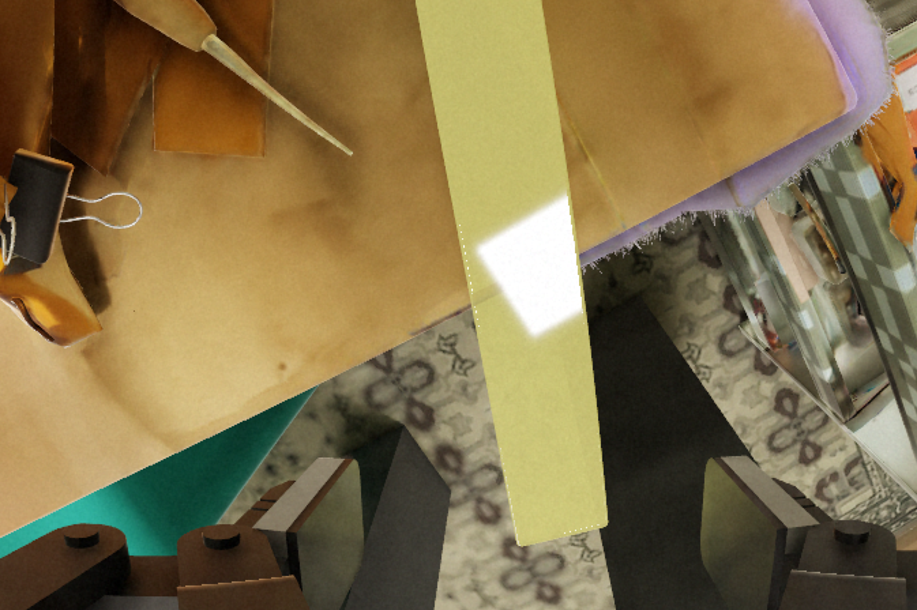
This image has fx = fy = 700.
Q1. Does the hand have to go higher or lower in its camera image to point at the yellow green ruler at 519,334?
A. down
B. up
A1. B

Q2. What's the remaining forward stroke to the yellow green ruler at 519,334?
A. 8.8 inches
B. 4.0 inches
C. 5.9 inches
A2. B

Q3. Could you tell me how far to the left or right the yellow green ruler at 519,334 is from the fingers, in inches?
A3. Left by 0.1 inches.

